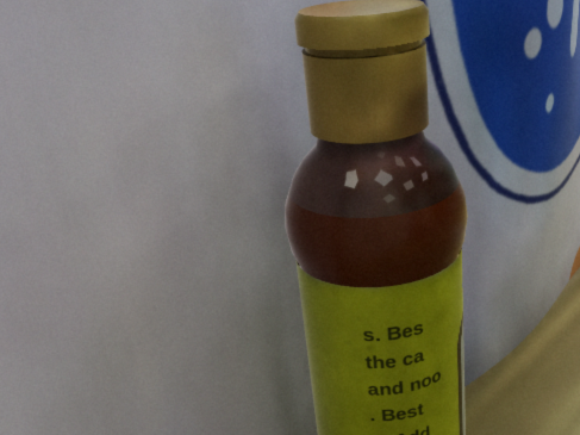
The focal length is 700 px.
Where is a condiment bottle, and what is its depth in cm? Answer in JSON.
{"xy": [384, 293], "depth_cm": 17.7}
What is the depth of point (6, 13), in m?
0.15
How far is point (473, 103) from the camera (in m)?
0.29
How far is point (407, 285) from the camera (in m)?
0.18
